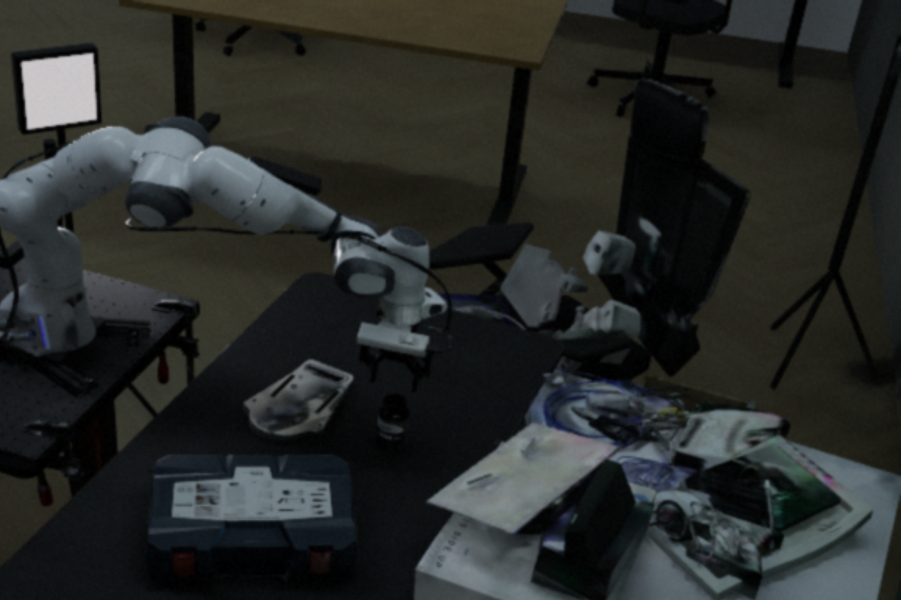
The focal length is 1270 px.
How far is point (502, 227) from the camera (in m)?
3.665
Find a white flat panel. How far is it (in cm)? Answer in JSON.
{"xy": [528, 467], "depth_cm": 232.7}
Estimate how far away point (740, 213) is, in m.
3.296
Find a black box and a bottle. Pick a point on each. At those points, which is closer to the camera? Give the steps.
Black box: pixel (578, 519), depth ≈ 213.4 cm
Bottle: pixel (394, 424), depth ≈ 257.9 cm
Depths: 213.4 < 257.9
Answer: black box
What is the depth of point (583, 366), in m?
3.202
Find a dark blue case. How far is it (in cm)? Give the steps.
Position in the image: (267, 497)
Edges: (147, 521), (356, 521)
Apparent size = 356 - 147 = 209 px
Real size ≈ 37.4 cm
Depth = focal length * real size / apparent size = 1270 * 37.4 / 209 = 227.3 cm
